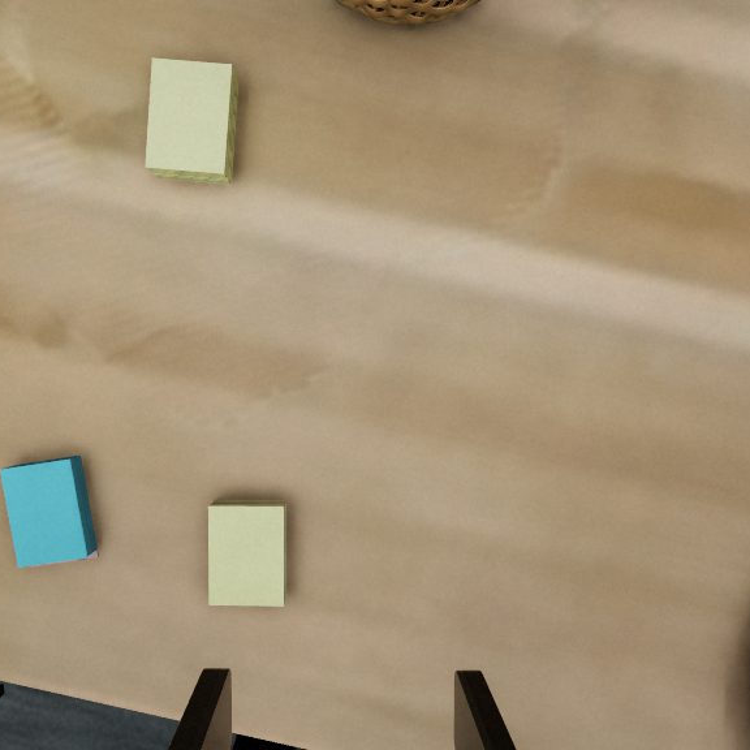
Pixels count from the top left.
Operator: What's the distance between the gripper's fingertips and the spot at pixel (93, 452)? No need to be exact. Write numbers in words.
Robot: Eighteen centimetres
Operator: How far ahead along the tool axis is the spot at pixel (550, 593) from the TCP? No need to be exact. Write numbers in words.
Robot: Twelve centimetres
Operator: For a straight-on approach to the spot at pixel (498, 370), what lateral and vertical repositioning does the gripper need first? No need to be exact. Write numbers in words.
Robot: Right eight centimetres / up eight centimetres
Operator: lateral offset of the spot at pixel (550, 593) from the gripper fingers? No need to be exact. Write numbers in words.
Robot: Right eleven centimetres
Operator: Please tell me the depth of the spot at pixel (498, 370) as seen from the camera. No need to be exact. Write numbers in words.
Robot: Twenty-three centimetres
